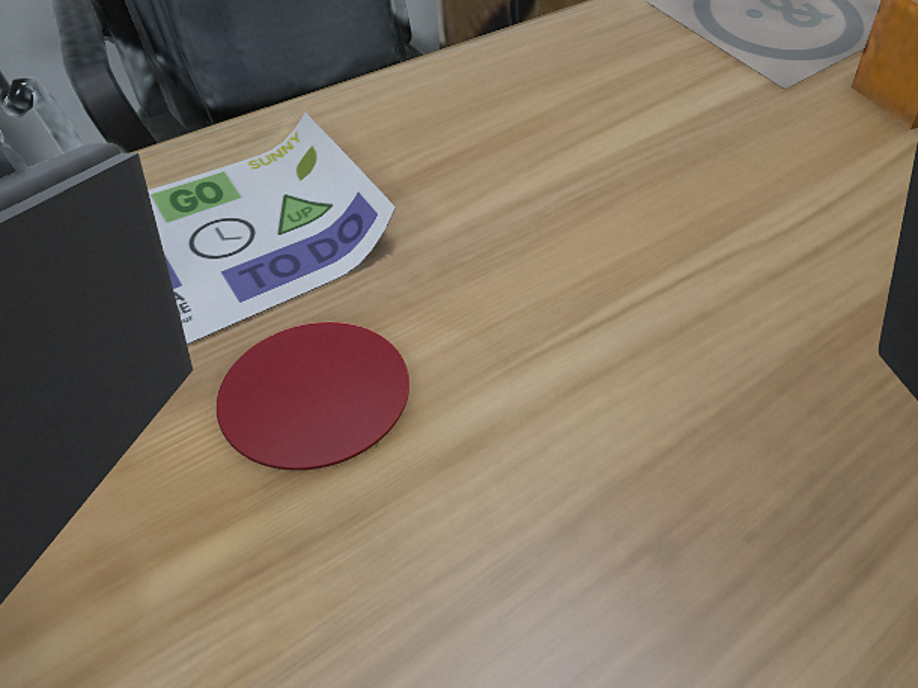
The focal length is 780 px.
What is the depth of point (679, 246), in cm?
45.4
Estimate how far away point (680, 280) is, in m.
0.433
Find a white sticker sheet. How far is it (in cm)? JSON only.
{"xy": [279, 196], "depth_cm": 47.0}
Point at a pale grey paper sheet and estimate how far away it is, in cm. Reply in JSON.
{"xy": [757, 11], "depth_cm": 67.0}
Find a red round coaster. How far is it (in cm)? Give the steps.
Pixel: (297, 390)
Edges: (219, 427), (406, 365)
Size in the image = √((406 - 219)² + (427 - 365)²) = 197 px
True size ≈ 8.8 cm
Depth = focal length × true size / size in the image = 780 × 8.8 / 197 = 34.8 cm
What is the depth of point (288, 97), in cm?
108.8
